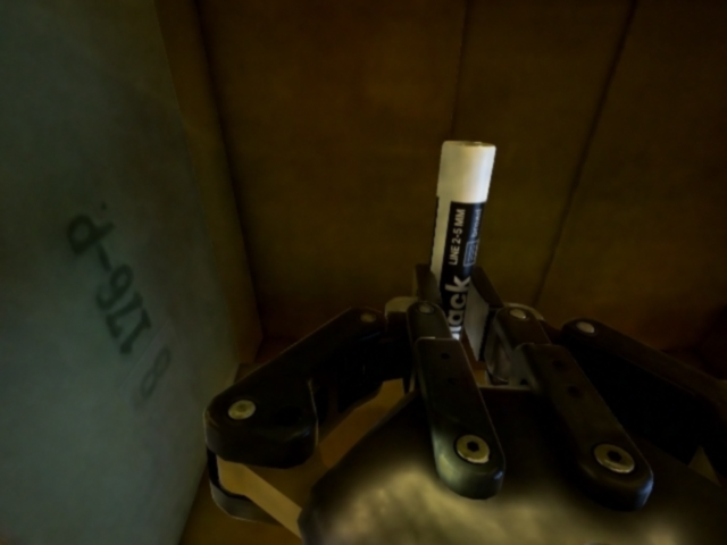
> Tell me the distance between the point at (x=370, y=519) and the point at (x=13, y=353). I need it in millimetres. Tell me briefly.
Just about 137 millimeters.
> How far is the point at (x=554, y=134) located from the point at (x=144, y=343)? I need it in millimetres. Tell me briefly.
Best guess: 303 millimeters.
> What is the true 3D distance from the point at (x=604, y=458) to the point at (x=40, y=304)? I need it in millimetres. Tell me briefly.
Roughly 173 millimeters.
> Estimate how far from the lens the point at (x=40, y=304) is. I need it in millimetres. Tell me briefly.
Roughly 144 millimeters from the viewpoint.
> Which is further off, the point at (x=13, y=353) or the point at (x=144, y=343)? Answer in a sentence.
My answer is the point at (x=144, y=343).
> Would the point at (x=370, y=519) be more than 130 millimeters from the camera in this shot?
no
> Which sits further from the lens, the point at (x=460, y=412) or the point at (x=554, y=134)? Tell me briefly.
Probably the point at (x=554, y=134).
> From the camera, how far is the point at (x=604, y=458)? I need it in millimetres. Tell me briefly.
Roughly 71 millimeters from the viewpoint.
